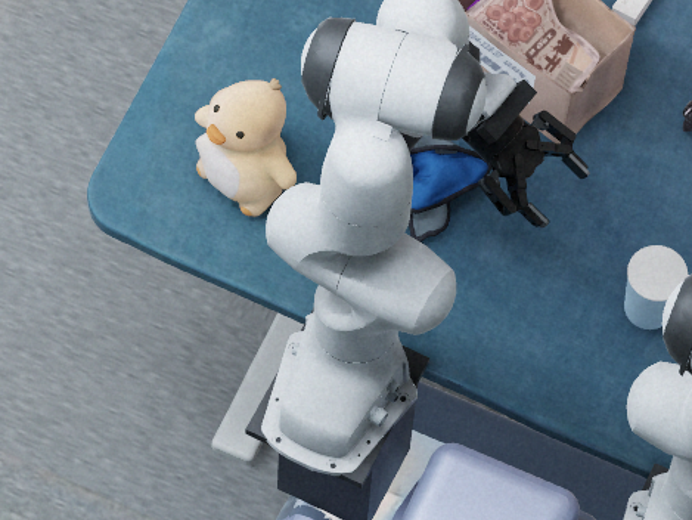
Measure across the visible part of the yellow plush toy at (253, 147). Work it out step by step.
True span ≈ 11.3 cm
Opposite edges: (200, 156), (284, 143)
Span in the image = √((284 − 200)² + (156 − 143)²) = 85 px
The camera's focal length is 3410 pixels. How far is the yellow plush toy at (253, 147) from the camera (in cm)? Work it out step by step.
Depth = focal length × true span / span in the image = 3410 × 11.3 / 85 = 453.3 cm
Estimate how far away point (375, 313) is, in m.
4.183
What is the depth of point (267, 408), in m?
4.475
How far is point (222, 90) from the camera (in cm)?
451.5
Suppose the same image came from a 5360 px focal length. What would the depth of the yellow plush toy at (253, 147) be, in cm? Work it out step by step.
Depth = focal length × true span / span in the image = 5360 × 11.3 / 85 = 712.6 cm
